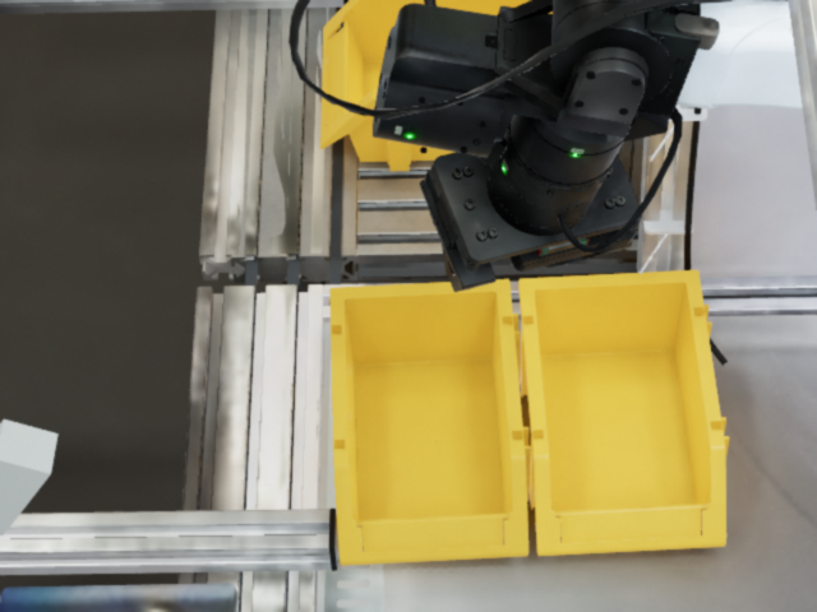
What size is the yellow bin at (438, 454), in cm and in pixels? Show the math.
Actual span ≈ 18.7 cm
Opposite edges: (423, 283), (437, 560)
Span in pixels = √((437 - 423)² + (560 - 283)²) = 277 px
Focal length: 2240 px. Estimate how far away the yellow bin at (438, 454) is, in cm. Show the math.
Distance = focal length × actual span / span in pixels = 2240 × 18.7 / 277 = 151.2 cm
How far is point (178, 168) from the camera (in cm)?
264.2
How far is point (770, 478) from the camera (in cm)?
148.0
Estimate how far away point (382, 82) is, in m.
1.129
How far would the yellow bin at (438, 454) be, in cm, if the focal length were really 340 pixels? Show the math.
Distance = focal length × actual span / span in pixels = 340 × 18.7 / 277 = 23.0 cm
